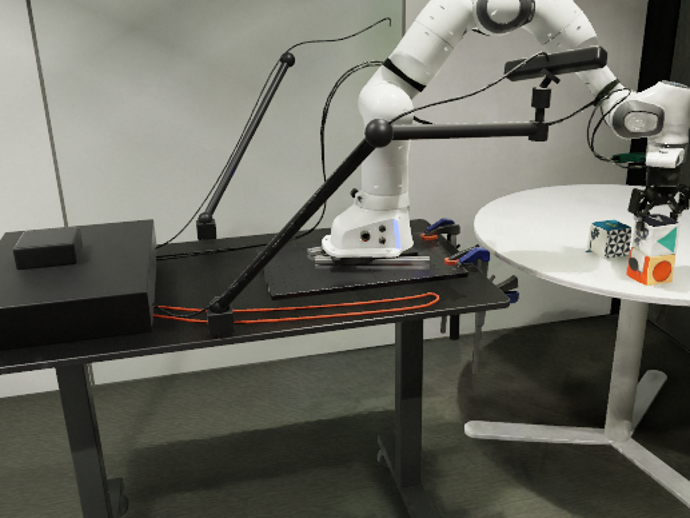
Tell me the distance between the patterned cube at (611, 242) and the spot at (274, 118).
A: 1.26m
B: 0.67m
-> A
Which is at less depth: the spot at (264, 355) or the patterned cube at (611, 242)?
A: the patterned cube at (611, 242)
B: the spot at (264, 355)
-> A
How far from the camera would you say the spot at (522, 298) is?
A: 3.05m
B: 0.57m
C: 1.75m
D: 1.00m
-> A
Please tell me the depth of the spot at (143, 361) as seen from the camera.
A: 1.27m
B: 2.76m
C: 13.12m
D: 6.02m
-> B
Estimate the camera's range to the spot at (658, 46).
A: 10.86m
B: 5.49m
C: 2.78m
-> C
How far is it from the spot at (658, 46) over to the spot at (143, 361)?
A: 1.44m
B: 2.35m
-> B
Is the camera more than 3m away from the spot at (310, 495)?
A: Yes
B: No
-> B
